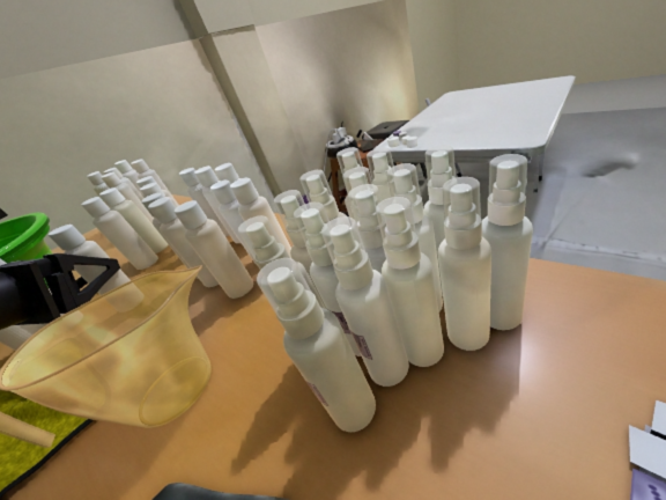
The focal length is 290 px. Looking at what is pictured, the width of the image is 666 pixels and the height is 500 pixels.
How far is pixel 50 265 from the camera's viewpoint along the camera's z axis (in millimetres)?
363

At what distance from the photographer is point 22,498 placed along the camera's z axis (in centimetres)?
28.3

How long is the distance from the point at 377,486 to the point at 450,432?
6.1 centimetres

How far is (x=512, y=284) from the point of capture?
0.211 metres

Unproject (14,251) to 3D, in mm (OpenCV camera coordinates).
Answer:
(-468, 2, 504)

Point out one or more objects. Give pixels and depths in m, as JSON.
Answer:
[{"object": "yellow plastic measuring jug", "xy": [154, 368], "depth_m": 0.252}, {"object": "white spray bottle", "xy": [458, 260], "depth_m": 0.187}]

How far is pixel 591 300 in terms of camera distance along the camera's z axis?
23.8 cm

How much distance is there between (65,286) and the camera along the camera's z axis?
0.365 m

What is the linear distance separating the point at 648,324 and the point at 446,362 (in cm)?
16.4

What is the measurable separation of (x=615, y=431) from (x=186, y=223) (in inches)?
16.28

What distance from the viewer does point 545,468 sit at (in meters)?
0.167

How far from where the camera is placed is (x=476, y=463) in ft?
0.598

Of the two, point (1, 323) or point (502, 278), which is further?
point (1, 323)

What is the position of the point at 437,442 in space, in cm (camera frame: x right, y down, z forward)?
(7.6, 13.6, 20.0)

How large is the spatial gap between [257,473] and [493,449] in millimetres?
172

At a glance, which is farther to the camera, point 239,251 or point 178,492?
point 239,251

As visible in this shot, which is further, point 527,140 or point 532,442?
point 527,140

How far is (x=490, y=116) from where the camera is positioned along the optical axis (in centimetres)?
125.0
